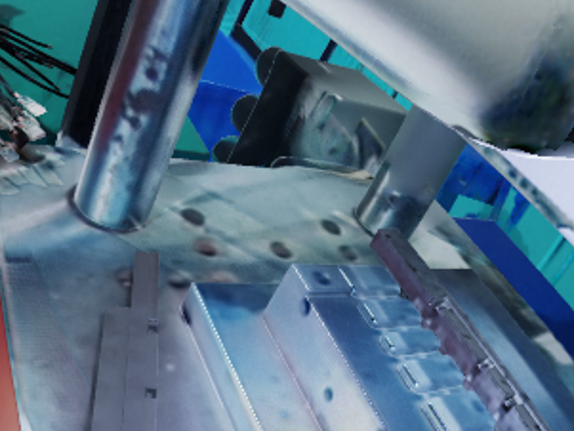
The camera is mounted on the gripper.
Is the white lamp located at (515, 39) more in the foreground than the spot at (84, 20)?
yes
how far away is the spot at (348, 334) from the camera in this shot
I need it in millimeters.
Around 244 mm.
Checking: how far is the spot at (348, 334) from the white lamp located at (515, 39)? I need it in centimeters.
Somewhere around 21.0 cm.
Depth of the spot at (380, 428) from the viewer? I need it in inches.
8.3 in from the camera.
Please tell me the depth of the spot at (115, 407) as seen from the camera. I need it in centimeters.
20.3 cm, roughly.
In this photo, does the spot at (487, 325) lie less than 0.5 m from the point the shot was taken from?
yes
